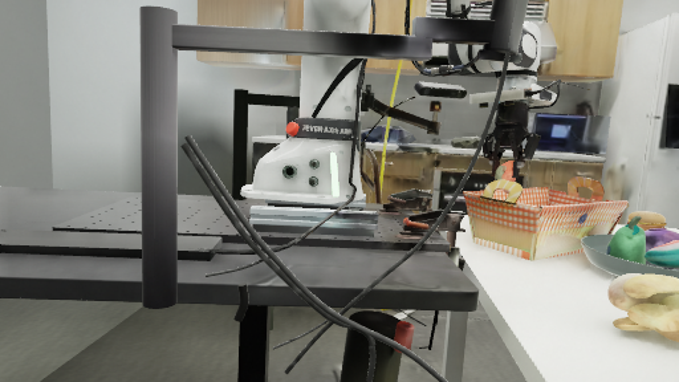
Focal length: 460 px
<question>What's the distance from my viewpoint to pixel <338, 275> (inches)?</question>
<answer>It's 23.1 in away.</answer>
<question>From this vantage point, how far off is pixel <391, 185> (inches)?</question>
<answer>Approximately 112.9 in.</answer>
<question>Which one's further back, pixel <214, 236> or pixel <482, 260>?</question>
<answer>That would be pixel <482, 260>.</answer>
<question>Please report the distance between the lens and pixel <147, 55>. Give it in inches.</question>
<answer>Its depth is about 17.0 in.</answer>
<question>How far into the scene is pixel <118, 361>, counting from the camera (inches)?</question>
<answer>Its depth is about 72.9 in.</answer>
<question>distance from camera to pixel <395, 215> (inches)?</question>
<answer>37.7 in.</answer>
<question>dist pixel <391, 185> to pixel <147, 55> (inches)?</question>
<answer>That's roughly 98.0 in.</answer>
<question>How far is pixel <338, 275> to pixel <395, 215> (inches)?</question>
<answer>Straight line: 15.4 in.</answer>
